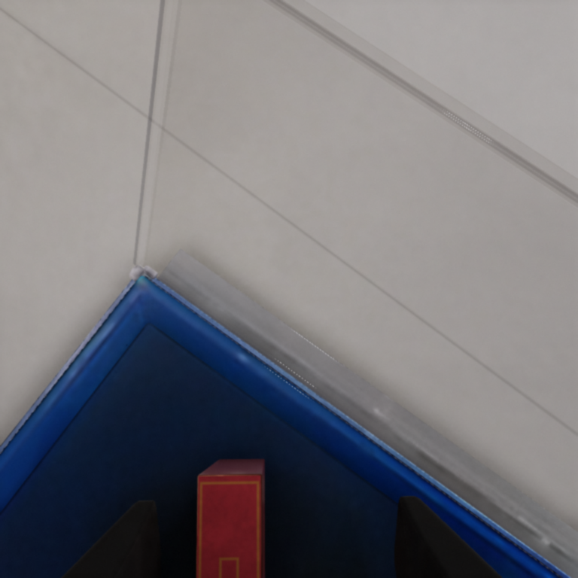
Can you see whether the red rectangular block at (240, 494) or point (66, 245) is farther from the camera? My answer is point (66, 245).
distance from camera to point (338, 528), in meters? About 0.143 m.
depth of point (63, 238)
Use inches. 6.8 in.
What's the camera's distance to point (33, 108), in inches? Looks like 7.0 in.
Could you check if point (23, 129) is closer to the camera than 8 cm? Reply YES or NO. NO.
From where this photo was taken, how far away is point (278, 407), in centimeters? It's roughly 14.8 cm from the lens.
